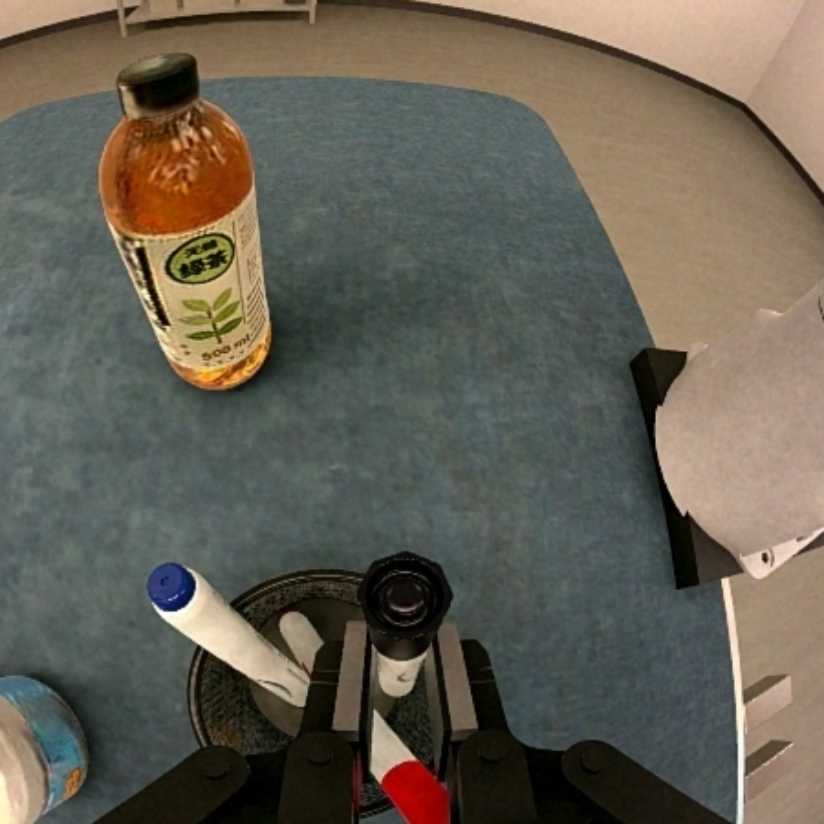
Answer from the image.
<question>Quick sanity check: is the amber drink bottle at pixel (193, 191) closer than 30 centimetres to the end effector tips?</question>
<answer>yes</answer>
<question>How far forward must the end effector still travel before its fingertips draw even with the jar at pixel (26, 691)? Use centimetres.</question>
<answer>That'd be 2.7 centimetres.</answer>
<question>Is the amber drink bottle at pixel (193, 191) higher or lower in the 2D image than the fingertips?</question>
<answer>The amber drink bottle at pixel (193, 191) is higher in the 2D image.</answer>
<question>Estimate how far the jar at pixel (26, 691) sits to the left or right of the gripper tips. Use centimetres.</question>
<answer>Looks like 18.3 centimetres to the left.</answer>
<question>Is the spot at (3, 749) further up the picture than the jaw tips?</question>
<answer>No.</answer>
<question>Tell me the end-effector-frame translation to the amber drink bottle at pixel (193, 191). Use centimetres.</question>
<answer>Move 7.2 centimetres to the left, 12.6 centimetres up and 7.2 centimetres forward.</answer>
